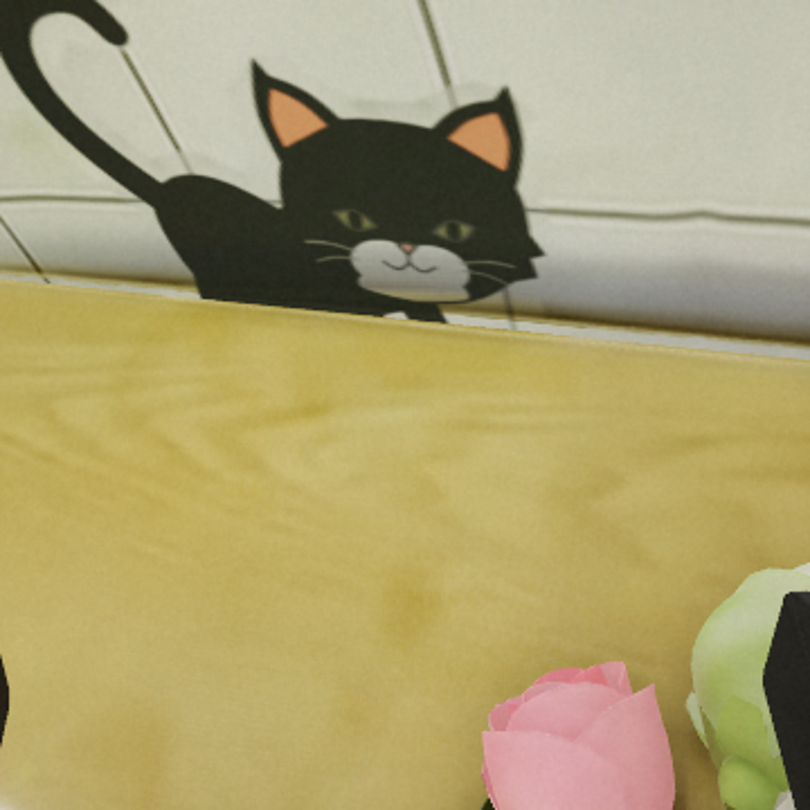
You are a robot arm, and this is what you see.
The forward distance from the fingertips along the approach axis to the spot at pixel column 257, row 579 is 168 millimetres.
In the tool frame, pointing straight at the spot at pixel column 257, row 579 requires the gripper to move down.
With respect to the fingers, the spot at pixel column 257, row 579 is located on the left.
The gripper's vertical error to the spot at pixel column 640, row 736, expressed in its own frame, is 93 millimetres down.
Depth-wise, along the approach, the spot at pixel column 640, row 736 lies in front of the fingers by 67 millimetres.
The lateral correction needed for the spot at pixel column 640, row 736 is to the right.
